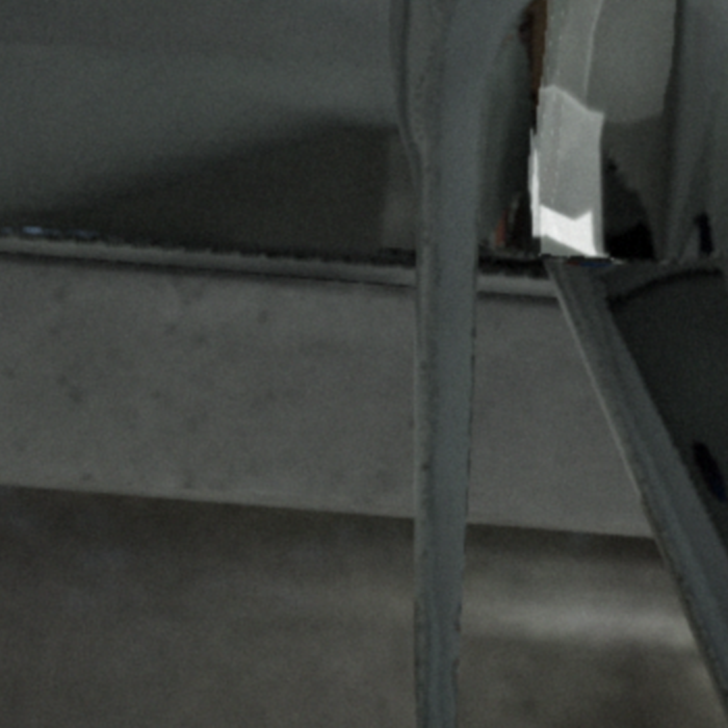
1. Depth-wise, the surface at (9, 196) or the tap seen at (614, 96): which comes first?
the tap seen at (614, 96)
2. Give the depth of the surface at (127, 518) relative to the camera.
0.426 meters
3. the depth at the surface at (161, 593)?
0.430 meters
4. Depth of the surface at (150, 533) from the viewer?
0.427 meters
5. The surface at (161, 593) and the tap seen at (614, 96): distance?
0.274 meters
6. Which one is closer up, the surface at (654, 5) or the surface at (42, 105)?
the surface at (654, 5)
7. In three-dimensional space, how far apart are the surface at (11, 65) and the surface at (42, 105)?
0.007 meters
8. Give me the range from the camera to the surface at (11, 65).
0.271 meters
